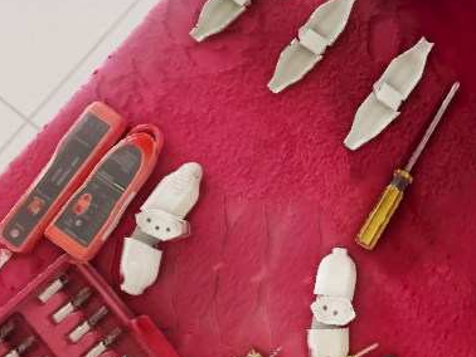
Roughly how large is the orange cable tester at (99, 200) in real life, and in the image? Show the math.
Actual size ≈ 13.2 cm
Edges: (64, 250), (154, 126)
Size in the image = √((154 - 64)² + (250 - 126)²) = 153 px
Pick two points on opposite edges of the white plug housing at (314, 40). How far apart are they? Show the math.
Actual size ≈ 3.2 cm
Edges: (299, 28), (324, 49)
Size in the image = √((324 - 299)² + (49 - 28)²) = 33 px
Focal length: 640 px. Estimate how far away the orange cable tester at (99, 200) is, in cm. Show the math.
Distance from the camera = focal length · actual size / size in the image = 640 · 13.2 / 153 = 55.2 cm
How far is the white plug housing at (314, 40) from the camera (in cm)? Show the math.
Distance from the camera = focal length · actual size / size in the image = 640 · 3.2 / 33 = 62.1 cm
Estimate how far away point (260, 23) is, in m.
0.614
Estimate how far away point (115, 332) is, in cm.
54.0
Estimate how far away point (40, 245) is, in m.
0.568
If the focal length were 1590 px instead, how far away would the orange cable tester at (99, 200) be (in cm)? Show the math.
Distance from the camera = focal length · actual size / size in the image = 1590 · 13.2 / 153 = 137.2 cm
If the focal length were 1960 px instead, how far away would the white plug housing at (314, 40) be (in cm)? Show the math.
Distance from the camera = focal length · actual size / size in the image = 1960 · 3.2 / 33 = 190.1 cm
